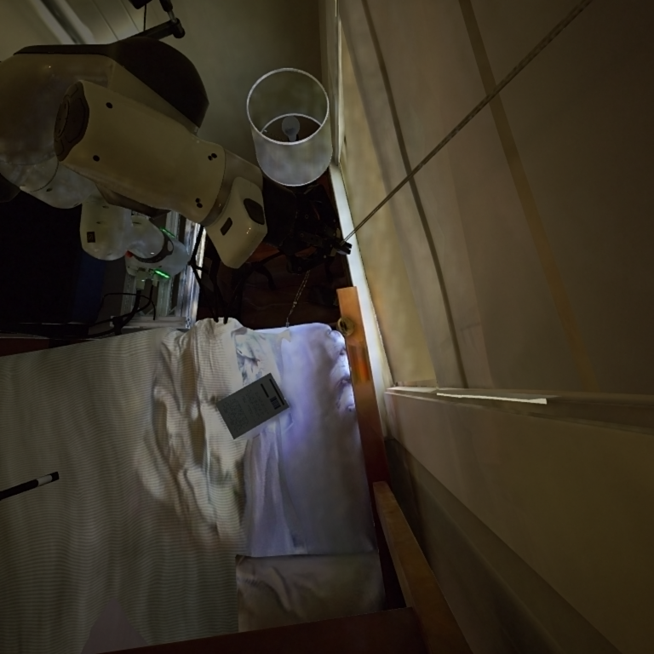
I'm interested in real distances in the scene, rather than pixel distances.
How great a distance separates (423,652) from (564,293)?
16.75 inches

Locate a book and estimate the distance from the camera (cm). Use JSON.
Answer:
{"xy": [258, 392], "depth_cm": 107.3}

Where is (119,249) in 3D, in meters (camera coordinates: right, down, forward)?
(-0.537, -0.202, 0.869)

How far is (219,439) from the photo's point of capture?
103.5 cm

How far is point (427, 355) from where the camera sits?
2.147ft

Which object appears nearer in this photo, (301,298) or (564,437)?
(564,437)

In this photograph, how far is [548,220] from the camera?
21.0cm

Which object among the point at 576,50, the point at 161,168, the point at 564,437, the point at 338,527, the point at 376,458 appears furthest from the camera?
the point at 338,527

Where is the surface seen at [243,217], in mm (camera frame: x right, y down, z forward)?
(-85, -111, 341)

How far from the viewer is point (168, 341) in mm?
1102

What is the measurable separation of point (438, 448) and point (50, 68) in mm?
750

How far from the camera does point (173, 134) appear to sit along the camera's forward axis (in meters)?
0.309

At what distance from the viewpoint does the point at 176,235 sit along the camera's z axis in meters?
1.268

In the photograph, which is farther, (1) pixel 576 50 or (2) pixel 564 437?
(2) pixel 564 437

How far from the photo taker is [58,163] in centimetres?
69.9

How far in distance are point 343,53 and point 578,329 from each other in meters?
0.934

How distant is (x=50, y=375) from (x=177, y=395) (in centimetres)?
42.1

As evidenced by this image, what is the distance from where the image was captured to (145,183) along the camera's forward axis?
311 mm

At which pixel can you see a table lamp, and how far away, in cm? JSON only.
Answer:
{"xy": [301, 163], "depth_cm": 112.0}
